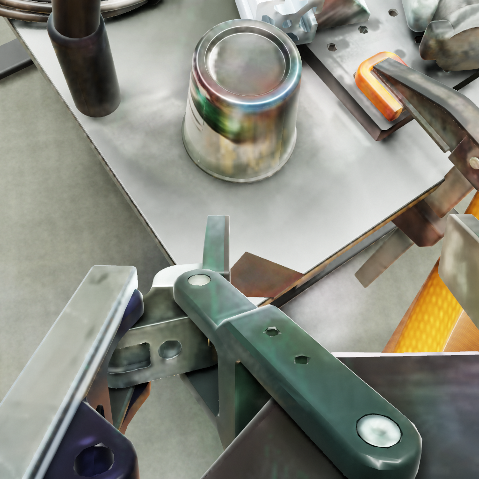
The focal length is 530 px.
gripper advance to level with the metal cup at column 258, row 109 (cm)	9.3
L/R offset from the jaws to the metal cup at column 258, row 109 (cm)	2.0 left
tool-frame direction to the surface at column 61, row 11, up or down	up
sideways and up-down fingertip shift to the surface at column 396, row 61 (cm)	6.3 right; 3.4 up
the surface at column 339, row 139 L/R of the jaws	right
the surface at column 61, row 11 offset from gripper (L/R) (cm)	11.0 left
